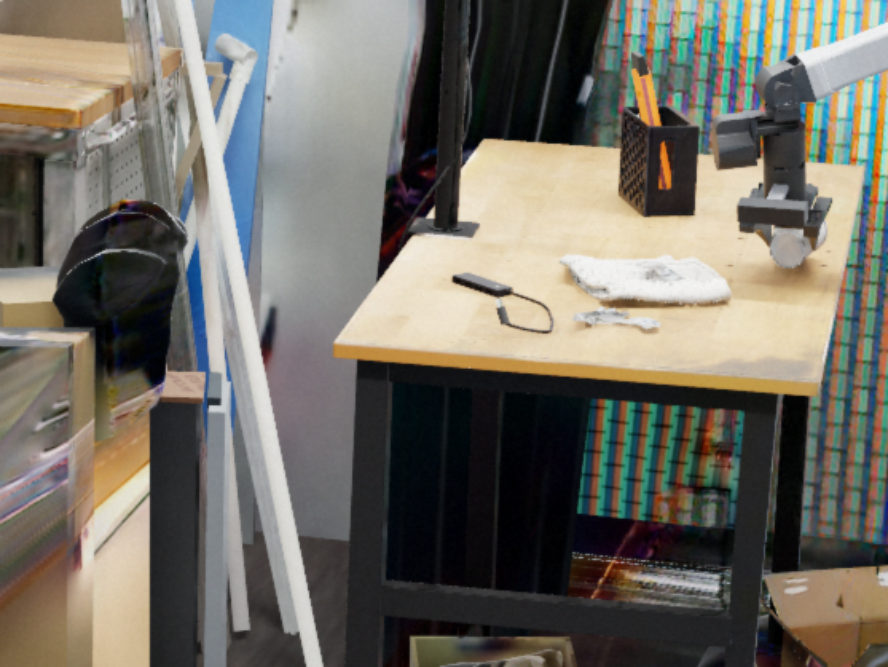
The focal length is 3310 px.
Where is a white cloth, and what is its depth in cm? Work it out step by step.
Location: (601, 286)
Endpoints: (570, 275), (726, 282)
Apparent size = sqrt((726 - 570)**2 + (282 - 275)**2) = 156 px
Actual size ~ 21.5 cm
Depth = focal length * actual size / apparent size = 3310 * 21.5 / 156 = 456.2 cm
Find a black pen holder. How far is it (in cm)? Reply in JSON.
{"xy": [646, 197], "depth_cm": 476.9}
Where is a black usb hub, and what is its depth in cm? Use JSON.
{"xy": [471, 283], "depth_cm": 436.1}
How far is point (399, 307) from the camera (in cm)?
426.6
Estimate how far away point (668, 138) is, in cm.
475.1
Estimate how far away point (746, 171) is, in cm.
508.8
